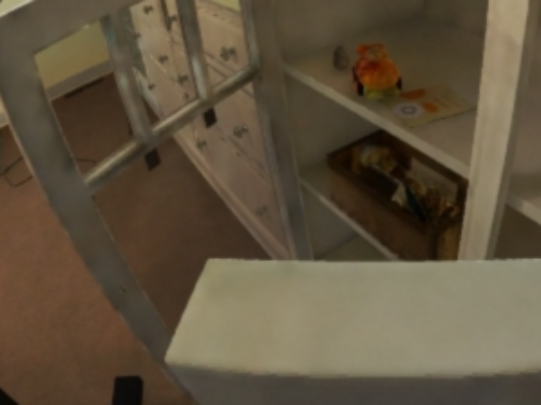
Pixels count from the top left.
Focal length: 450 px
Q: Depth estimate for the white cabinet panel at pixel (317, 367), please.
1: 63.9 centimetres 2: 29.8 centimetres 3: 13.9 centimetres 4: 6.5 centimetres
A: 4
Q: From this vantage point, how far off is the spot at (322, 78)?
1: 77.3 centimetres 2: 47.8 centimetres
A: 1
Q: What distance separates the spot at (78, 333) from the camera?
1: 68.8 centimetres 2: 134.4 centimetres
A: 2
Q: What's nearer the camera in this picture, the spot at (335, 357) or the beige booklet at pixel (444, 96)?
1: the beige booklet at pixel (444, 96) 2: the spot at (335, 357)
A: 2
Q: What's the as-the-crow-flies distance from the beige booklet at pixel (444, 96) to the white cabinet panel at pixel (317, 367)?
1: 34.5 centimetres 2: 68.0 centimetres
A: 2
